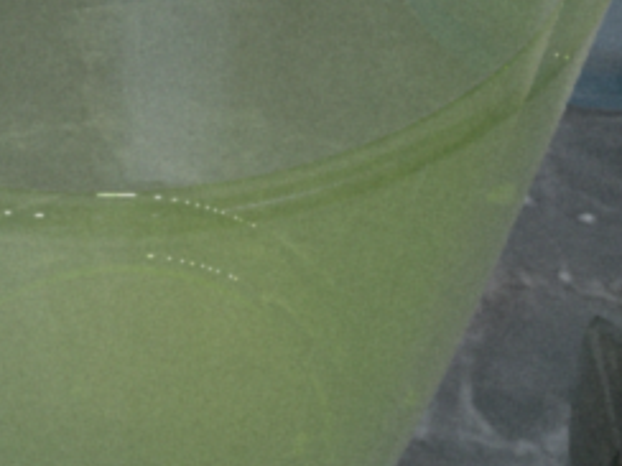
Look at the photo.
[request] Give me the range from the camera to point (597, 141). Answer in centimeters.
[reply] 23.8 centimeters
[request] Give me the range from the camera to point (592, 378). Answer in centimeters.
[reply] 14.3 centimeters
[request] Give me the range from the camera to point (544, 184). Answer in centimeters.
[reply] 23.2 centimeters
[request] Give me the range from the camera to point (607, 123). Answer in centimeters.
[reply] 24.1 centimeters
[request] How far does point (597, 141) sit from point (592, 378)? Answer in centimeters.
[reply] 10.0 centimeters
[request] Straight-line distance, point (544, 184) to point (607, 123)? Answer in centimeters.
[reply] 1.7 centimeters
